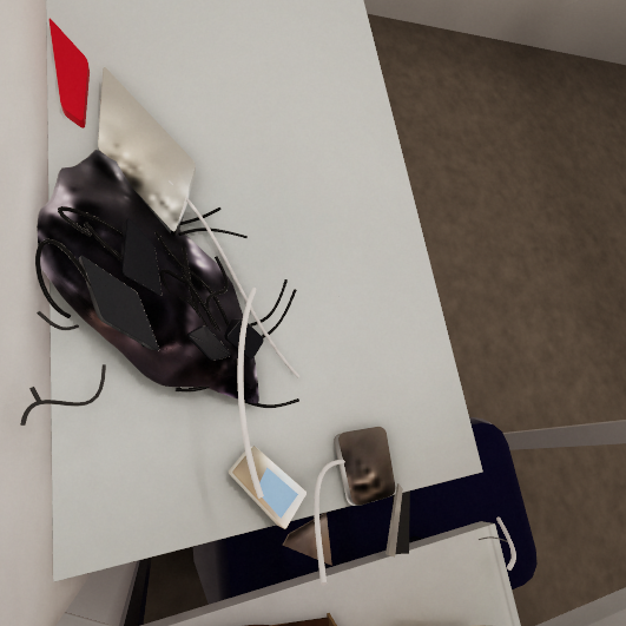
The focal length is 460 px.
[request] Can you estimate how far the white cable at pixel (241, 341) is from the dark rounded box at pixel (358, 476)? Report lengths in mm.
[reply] around 186 mm
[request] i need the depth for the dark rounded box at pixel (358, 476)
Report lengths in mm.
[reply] around 428 mm
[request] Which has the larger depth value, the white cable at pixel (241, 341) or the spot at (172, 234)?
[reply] the spot at (172, 234)
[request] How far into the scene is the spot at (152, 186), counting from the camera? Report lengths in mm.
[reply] around 447 mm
